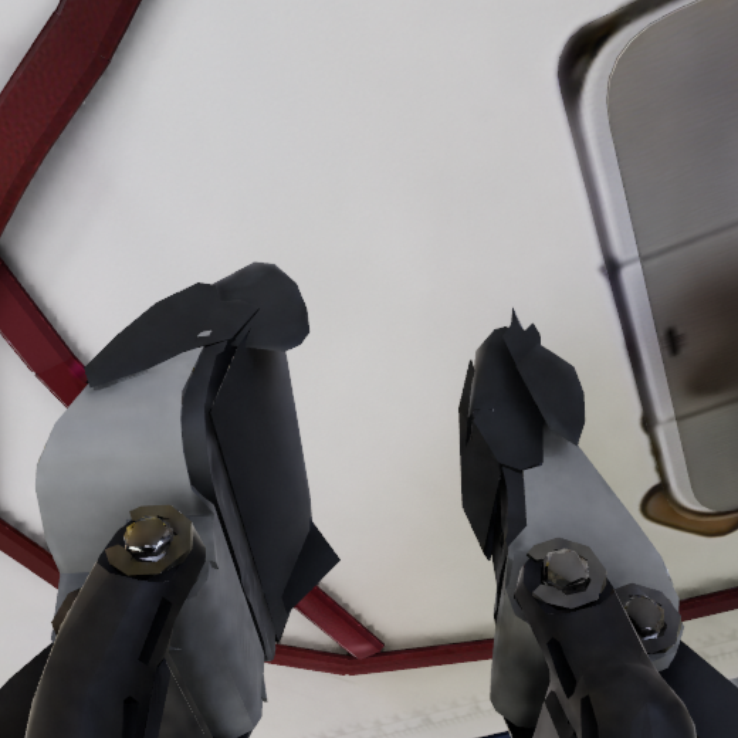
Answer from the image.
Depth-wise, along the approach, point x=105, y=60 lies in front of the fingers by 8.5 cm.
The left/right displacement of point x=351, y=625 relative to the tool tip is 1.5 cm left.
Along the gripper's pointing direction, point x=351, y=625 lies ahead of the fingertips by 5.4 cm.
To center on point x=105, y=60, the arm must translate left.
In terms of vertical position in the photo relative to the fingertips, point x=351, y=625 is further down.
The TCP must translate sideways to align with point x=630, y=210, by 6.5 cm right.
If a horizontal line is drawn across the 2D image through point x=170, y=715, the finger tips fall above it.
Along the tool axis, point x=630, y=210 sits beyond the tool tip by 8.9 cm.
